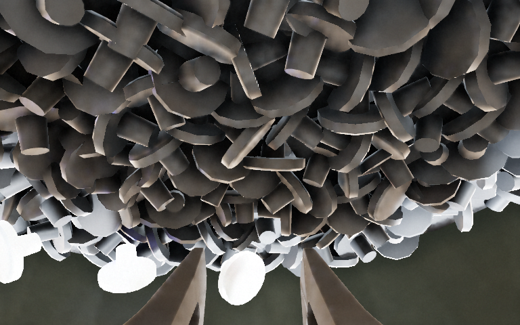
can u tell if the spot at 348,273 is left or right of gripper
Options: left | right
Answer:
right
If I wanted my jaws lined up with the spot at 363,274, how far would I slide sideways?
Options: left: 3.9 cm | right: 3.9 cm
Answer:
right: 3.9 cm
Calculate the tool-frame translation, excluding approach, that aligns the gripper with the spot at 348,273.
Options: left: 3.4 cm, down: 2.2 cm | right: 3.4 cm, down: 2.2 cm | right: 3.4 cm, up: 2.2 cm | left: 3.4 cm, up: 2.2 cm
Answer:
right: 3.4 cm, down: 2.2 cm
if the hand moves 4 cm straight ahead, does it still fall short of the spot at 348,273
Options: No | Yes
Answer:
No
